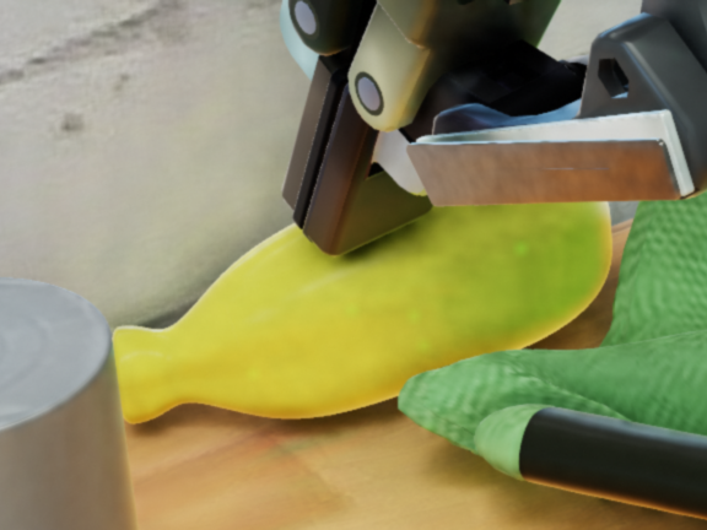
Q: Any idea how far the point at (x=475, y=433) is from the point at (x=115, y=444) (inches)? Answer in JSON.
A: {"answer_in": 2.9}
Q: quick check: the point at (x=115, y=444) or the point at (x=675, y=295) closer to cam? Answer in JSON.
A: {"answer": "point at (x=115, y=444)"}
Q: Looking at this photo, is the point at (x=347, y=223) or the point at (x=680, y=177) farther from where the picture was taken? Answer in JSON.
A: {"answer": "point at (x=347, y=223)"}
